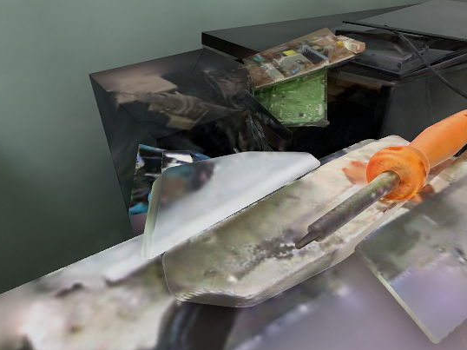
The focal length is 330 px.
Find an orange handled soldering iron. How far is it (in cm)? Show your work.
Location: (412, 169)
Edges: (375, 152), (398, 200)
Size in the image = sqrt((398 - 375)^2 + (200 - 152)^2) = 53 px
Actual size: about 2.7 cm
Depth = focal length * actual size / size in the image = 330 * 2.7 / 53 = 16.8 cm
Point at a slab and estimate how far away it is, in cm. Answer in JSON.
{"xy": [232, 184], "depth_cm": 15.4}
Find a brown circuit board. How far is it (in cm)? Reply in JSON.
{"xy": [311, 49], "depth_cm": 59.4}
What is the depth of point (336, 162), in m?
0.20
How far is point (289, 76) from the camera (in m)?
0.56
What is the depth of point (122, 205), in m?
1.08
